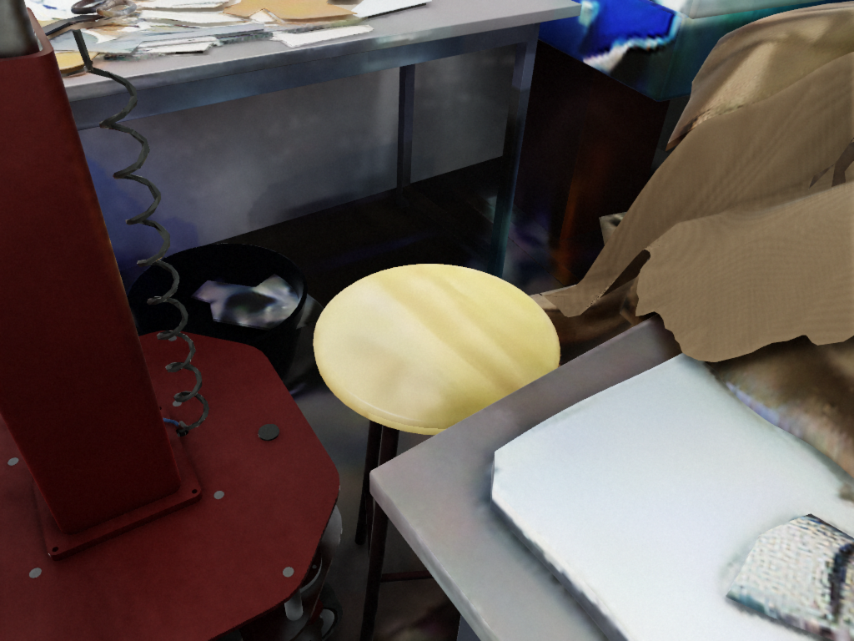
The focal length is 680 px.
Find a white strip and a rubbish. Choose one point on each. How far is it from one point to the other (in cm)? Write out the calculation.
White strip: pixel (311, 37), depth ≈ 109.1 cm
Rubbish: pixel (243, 307), depth ≈ 135.6 cm
Offset in the image plane ≈ 46.5 cm
Depth offset = 135.6 - 109.1 = 26.5 cm
Total distance = √(offset in the image plane² + depth offset²) = √(46.5² + 26.5²) = 53.5 cm
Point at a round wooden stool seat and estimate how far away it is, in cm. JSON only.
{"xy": [389, 349], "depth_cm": 73.4}
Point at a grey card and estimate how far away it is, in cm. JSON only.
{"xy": [106, 44], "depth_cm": 99.0}
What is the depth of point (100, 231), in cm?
59.4
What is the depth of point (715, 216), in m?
0.615
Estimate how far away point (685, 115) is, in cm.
70.9
